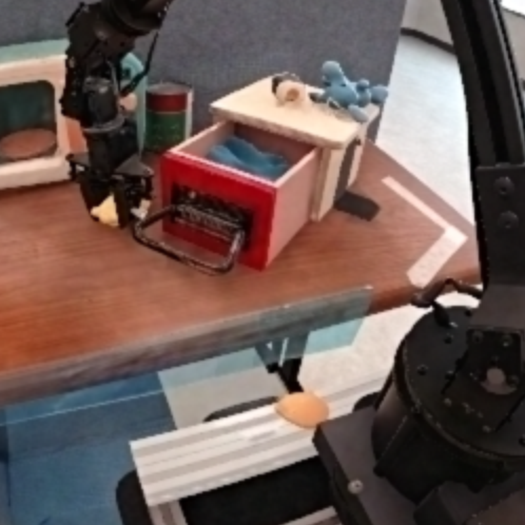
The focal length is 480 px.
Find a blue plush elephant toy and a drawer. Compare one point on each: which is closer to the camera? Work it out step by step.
Blue plush elephant toy: pixel (342, 89), depth ≈ 47.8 cm
Drawer: pixel (266, 209), depth ≈ 39.3 cm
Depths: 39.3 < 47.8
Closer: drawer
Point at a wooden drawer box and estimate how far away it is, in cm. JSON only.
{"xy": [260, 106], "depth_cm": 48.4}
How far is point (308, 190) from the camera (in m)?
0.470
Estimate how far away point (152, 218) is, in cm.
41.7
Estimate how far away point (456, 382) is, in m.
0.195
